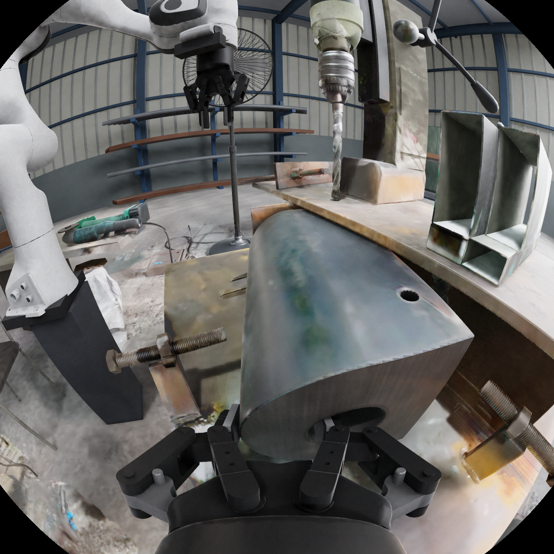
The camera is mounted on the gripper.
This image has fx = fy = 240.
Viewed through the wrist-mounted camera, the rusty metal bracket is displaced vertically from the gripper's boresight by 31.9 cm up.
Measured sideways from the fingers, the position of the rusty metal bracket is 2.5 cm right.
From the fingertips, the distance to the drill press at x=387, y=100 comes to 42.2 cm.
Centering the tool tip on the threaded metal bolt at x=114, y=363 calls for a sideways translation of 16.6 cm left.
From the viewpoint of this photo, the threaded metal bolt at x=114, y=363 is 19.2 cm away.
